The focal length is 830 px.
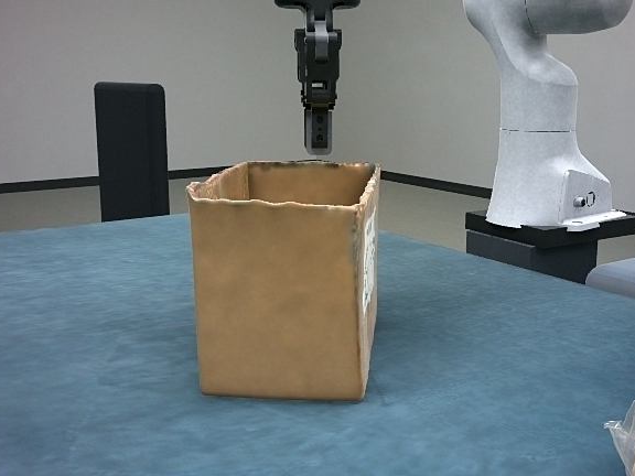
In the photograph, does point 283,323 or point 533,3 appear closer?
point 283,323

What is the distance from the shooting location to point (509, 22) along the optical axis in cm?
119.2

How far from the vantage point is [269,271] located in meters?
0.616

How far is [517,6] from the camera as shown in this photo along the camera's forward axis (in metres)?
1.176

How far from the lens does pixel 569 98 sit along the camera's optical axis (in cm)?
118.8

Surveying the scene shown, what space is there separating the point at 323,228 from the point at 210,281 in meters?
0.099

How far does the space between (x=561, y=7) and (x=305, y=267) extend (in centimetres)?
71.1

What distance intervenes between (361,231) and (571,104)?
700 mm

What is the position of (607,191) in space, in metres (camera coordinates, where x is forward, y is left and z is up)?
(1.270, -0.447, 0.072)

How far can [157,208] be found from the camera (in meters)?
2.144

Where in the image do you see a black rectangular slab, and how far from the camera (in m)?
[125, 143], 2.250 m

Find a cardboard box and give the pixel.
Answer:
[305, 248]

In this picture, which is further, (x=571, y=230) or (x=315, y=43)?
(x=571, y=230)

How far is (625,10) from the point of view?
1.124 meters

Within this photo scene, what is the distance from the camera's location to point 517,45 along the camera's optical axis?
1.194 metres

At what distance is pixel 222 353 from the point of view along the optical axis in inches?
25.20

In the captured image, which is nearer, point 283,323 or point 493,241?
point 283,323

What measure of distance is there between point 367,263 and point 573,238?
61.0 cm

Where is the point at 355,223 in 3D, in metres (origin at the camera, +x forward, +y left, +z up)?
(0.602, -0.027, 0.011)
